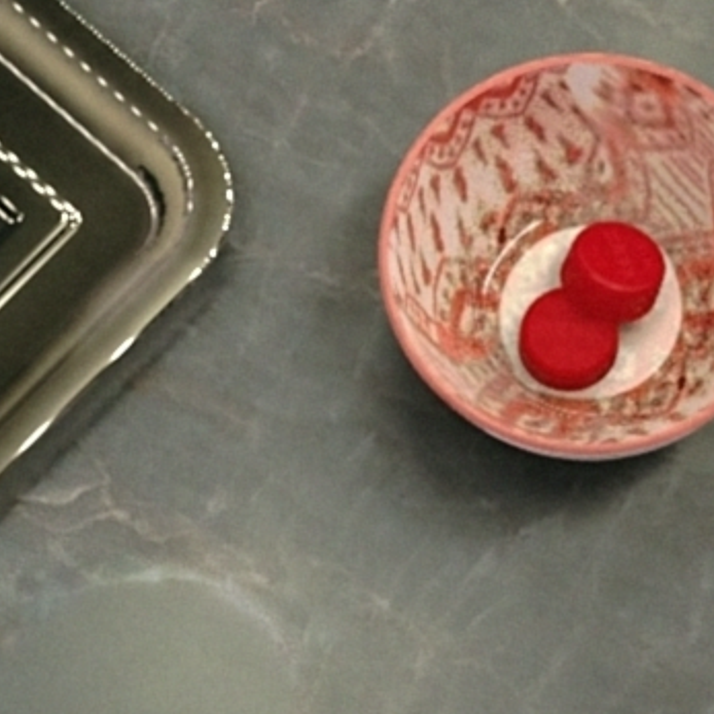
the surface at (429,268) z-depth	1.35 m
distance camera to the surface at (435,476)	1.36 m
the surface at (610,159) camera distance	1.36 m
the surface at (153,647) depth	1.34 m
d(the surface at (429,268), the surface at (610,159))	0.06 m
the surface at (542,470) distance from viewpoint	1.36 m
